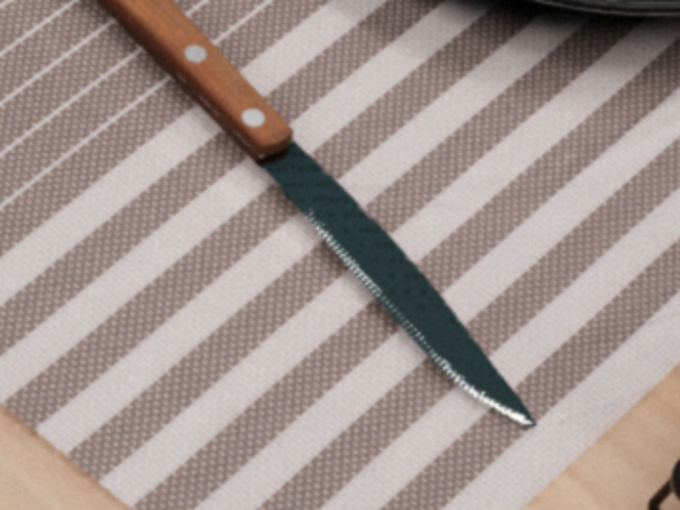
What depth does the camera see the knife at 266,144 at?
38.2 inches

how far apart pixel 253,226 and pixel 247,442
2.8 inches

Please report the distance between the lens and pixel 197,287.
37.3 inches

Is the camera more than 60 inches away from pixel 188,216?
no

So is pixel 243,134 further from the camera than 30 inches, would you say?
yes

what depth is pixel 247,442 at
36.2 inches

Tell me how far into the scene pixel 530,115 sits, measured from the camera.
39.4 inches

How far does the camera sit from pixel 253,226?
37.9 inches

